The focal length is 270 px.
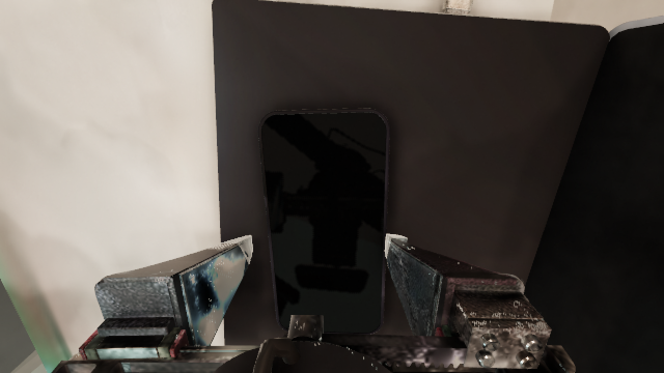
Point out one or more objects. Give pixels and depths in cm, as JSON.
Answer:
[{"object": "black phone", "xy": [338, 252], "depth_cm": 18.4}]

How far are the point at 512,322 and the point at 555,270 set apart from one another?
0.126 metres

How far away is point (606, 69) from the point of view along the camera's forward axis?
14.9 cm

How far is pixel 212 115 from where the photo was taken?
18.9cm

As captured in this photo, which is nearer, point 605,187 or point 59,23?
point 605,187

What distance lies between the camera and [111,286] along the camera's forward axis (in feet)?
0.318

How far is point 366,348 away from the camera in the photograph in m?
0.088

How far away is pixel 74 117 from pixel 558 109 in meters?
0.323

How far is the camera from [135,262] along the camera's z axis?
22.6cm

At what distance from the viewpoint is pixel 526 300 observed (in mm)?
95

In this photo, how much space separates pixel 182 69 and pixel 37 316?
27.1cm

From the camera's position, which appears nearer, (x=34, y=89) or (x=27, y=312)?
(x=34, y=89)

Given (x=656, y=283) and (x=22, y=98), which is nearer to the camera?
(x=656, y=283)

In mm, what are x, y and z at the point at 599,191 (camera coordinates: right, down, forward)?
(153, 3, 154)

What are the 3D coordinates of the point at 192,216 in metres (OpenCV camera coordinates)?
(-0.110, 0.023, 0.211)

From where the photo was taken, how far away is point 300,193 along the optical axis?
0.571ft

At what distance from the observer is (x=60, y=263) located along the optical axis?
0.230 metres

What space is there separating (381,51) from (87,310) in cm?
32.6
